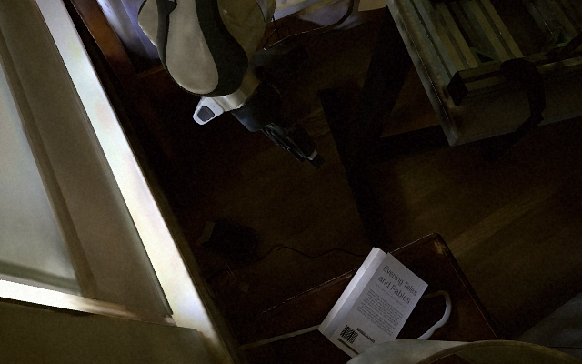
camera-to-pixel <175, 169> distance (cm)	135.1
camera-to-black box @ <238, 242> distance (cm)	130.8
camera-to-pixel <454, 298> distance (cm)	78.1
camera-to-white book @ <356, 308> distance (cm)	71.6
